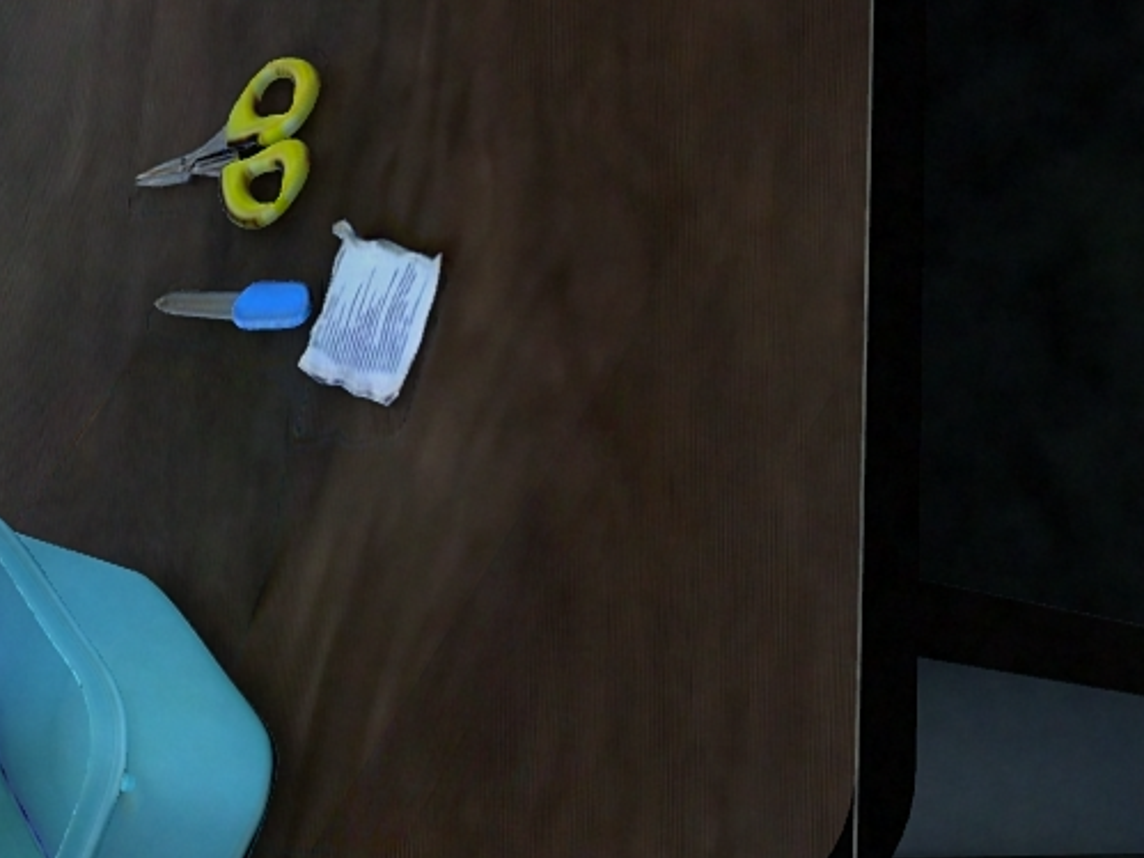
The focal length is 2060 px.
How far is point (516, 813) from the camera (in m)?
0.488
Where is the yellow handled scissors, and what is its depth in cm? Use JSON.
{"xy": [251, 127], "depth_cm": 63.8}
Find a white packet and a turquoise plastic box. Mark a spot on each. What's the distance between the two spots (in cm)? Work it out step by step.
White packet: at (381, 326), depth: about 56.2 cm
Turquoise plastic box: at (35, 820), depth: about 62.4 cm
Offset in the image plane: about 18.4 cm
Depth offset = 62.4 - 56.2 = 6.2 cm
Distance = sqrt(offset in the image plane^2 + depth offset^2) = sqrt(18.4^2 + 6.2^2) = 19.4 cm
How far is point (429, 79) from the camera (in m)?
0.580
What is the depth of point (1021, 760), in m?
0.677
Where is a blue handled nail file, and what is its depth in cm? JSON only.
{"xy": [276, 308], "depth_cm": 61.0}
